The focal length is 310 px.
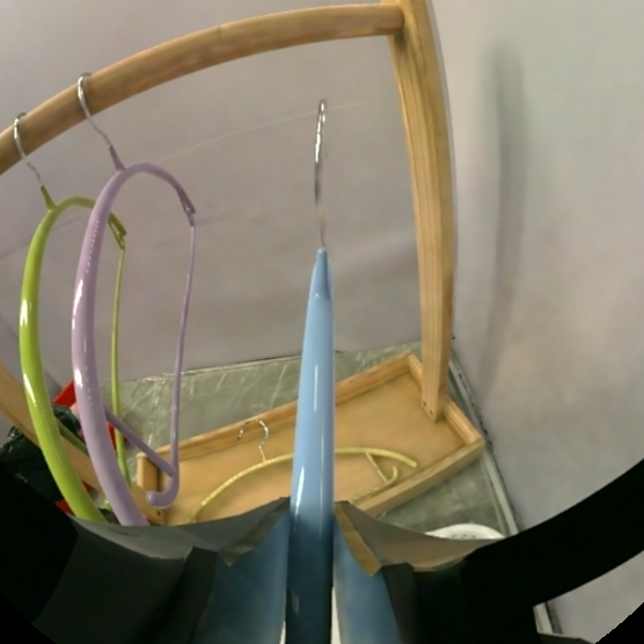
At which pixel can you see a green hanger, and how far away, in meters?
[33, 358], 0.097 meters

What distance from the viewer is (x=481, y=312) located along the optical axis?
1.443ft

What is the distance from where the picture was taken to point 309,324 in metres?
0.117

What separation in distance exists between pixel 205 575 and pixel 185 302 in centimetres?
24.7

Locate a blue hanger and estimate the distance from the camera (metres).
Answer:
[302, 554], 0.061 metres

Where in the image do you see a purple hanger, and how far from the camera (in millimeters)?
[112,473], 91 millimeters

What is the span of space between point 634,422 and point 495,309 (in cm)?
25.8

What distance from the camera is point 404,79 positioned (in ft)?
0.661

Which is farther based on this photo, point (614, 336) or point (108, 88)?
point (614, 336)

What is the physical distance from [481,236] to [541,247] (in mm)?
151

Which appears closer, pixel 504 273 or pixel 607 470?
pixel 607 470

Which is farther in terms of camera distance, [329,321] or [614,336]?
[614,336]

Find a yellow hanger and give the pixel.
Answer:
(250, 470)

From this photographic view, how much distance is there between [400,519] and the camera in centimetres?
39.7

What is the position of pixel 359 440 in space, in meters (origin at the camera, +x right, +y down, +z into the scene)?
(0.063, 0.204, 0.510)

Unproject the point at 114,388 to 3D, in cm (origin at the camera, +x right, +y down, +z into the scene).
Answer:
(-14.1, 5.1, 18.1)

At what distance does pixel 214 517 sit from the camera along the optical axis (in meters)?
0.446

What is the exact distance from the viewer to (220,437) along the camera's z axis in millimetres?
530

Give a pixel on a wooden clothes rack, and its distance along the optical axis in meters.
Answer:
[396, 392], 0.564 meters

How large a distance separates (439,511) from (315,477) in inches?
17.11

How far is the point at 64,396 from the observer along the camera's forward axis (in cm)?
64.8

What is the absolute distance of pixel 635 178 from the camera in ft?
0.349
